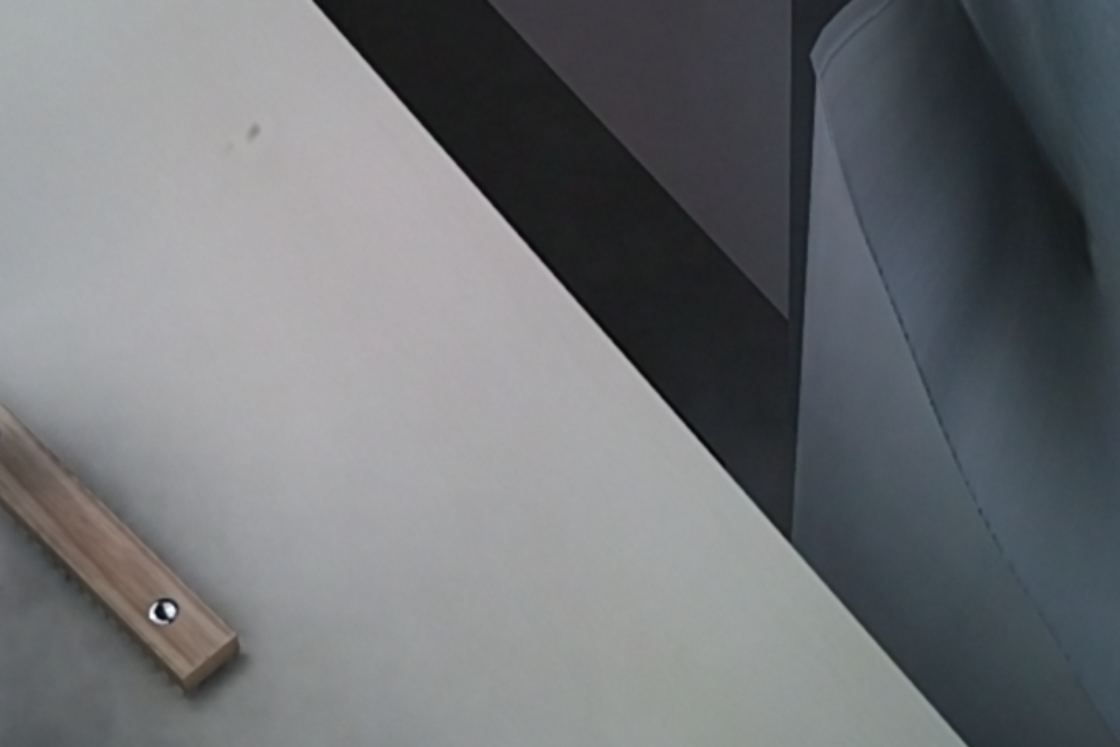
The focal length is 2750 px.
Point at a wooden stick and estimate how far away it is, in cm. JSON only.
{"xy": [169, 615], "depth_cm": 69.1}
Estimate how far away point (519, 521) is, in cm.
70.7
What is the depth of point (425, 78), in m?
1.785
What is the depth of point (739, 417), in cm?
160.0
